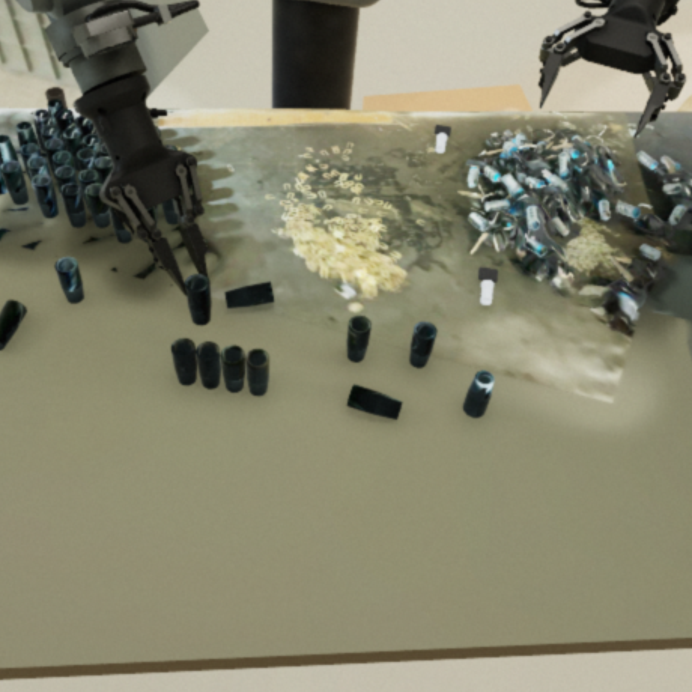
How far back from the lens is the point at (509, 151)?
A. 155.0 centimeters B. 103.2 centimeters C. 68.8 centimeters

B.

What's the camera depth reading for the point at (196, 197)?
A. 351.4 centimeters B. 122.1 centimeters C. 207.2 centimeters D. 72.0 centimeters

D.

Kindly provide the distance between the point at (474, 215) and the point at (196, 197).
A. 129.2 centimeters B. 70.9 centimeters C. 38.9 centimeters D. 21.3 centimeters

C.

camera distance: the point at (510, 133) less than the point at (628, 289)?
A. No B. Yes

A.

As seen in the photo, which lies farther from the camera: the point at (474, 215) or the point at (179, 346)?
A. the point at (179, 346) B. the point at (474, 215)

B.

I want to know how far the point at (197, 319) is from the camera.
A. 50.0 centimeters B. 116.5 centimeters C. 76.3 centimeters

C.

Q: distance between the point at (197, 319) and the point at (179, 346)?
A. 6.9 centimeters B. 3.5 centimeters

B.

